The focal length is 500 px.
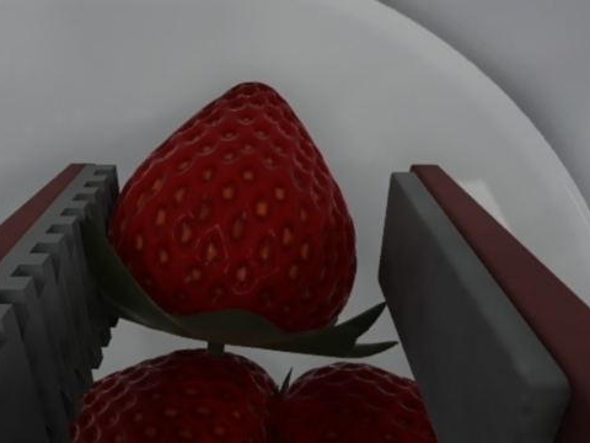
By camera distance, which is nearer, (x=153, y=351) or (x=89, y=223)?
(x=89, y=223)

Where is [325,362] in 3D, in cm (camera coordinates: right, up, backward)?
(0.5, -2.6, -9.2)

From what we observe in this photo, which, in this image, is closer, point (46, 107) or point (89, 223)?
point (89, 223)

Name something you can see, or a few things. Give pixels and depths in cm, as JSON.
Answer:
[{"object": "red strawberry", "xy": [205, 270], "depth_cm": 5.5}]

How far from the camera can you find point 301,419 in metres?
0.072

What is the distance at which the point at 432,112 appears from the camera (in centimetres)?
7.9

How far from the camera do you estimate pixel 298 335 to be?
0.057 m

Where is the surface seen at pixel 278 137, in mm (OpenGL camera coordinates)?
(-2, 11, -65)

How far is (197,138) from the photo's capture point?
64 mm

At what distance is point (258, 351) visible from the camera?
0.091m

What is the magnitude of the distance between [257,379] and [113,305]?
1.01 inches

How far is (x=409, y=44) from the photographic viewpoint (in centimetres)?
7.7

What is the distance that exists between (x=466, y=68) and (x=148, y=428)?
2.72 inches

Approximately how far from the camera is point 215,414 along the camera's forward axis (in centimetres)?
6.8

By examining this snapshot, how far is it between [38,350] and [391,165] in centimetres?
5.7

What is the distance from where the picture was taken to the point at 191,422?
0.066 meters
